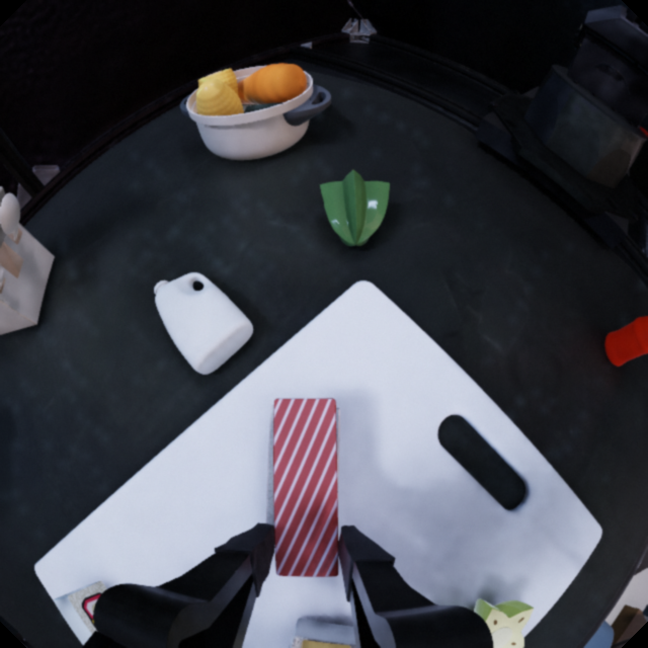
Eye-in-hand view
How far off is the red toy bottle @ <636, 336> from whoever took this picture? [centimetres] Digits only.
13.9
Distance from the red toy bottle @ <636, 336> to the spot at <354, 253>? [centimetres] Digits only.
22.8
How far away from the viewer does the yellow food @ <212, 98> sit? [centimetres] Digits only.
17.7
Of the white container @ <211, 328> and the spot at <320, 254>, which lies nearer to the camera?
white container @ <211, 328>
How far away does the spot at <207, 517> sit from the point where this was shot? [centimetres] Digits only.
13.6
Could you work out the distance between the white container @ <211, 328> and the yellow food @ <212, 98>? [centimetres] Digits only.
17.9
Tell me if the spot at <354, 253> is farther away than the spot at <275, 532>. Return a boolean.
True
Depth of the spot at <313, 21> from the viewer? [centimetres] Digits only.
33.2
